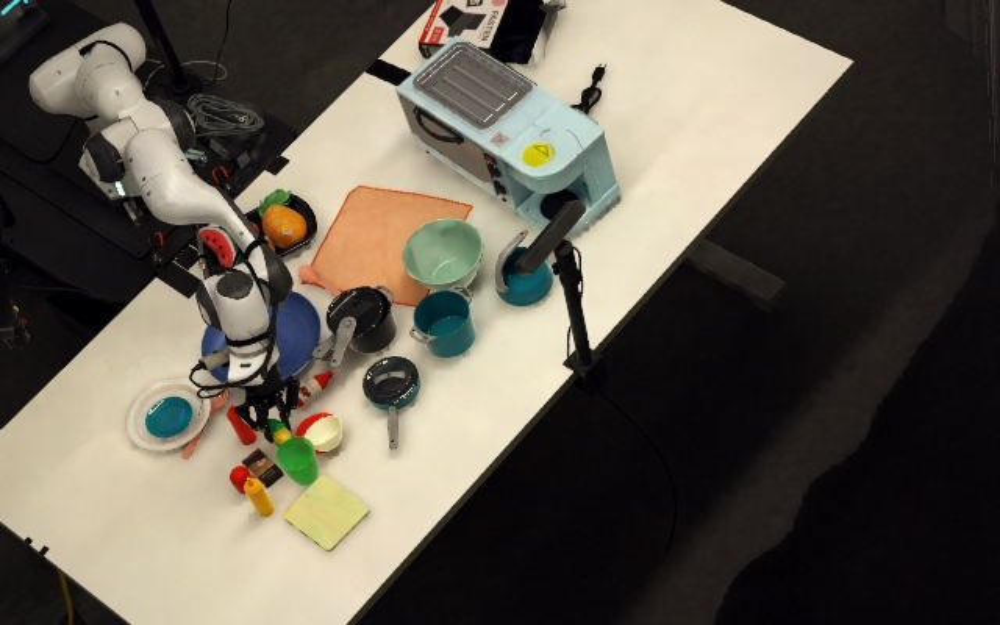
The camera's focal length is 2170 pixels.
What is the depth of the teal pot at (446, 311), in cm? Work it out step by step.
Actual size: about 13.3 cm
Edge pixels: (439, 290), (445, 357)
Apparent size = sqrt((445 - 439)^2 + (357 - 290)^2) = 67 px
Depth = focal length * actual size / apparent size = 2170 * 13.3 / 67 = 430.8 cm
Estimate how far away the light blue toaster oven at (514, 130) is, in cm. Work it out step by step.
Actual size: about 24.8 cm
Edge pixels: (477, 184), (543, 90)
Apparent size = sqrt((543 - 477)^2 + (184 - 90)^2) = 115 px
Depth = focal length * actual size / apparent size = 2170 * 24.8 / 115 = 468.0 cm
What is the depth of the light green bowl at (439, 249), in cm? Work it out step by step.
Actual size: about 16.2 cm
Edge pixels: (401, 255), (482, 255)
Apparent size = 482 - 401 = 81 px
Depth = focal length * actual size / apparent size = 2170 * 16.2 / 81 = 434.0 cm
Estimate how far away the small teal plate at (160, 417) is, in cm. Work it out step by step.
Actual size: about 9.5 cm
Edge pixels: (146, 417), (192, 417)
Apparent size = 192 - 146 = 46 px
Depth = focal length * actual size / apparent size = 2170 * 9.5 / 46 = 448.2 cm
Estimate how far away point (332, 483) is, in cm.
414.6
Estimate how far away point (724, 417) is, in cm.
499.3
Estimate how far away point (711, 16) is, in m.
4.689
